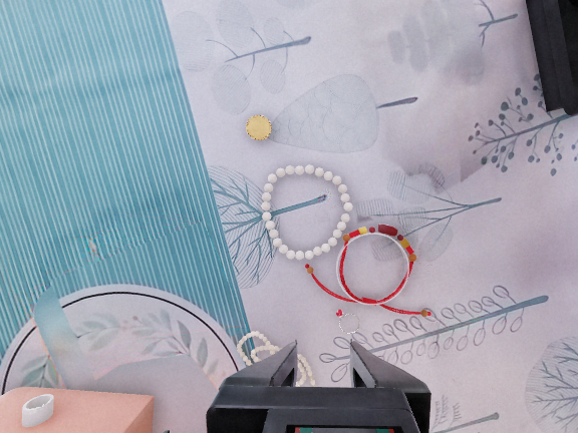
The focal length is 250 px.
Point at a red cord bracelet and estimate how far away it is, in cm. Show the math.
Location: (390, 231)
Edges: (365, 304), (383, 223)
Apparent size = √((383 - 365)² + (304 - 223)²) = 83 px
Real size ≈ 6.8 cm
Distance = focal length × real size / apparent size = 250 × 6.8 / 83 = 20.5 cm
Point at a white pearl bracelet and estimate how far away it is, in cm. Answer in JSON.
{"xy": [333, 242], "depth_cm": 20.2}
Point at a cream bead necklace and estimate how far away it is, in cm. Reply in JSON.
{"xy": [257, 348], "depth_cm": 21.0}
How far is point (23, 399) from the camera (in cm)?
19.7
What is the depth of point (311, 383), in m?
0.212
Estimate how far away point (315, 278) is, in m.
0.207
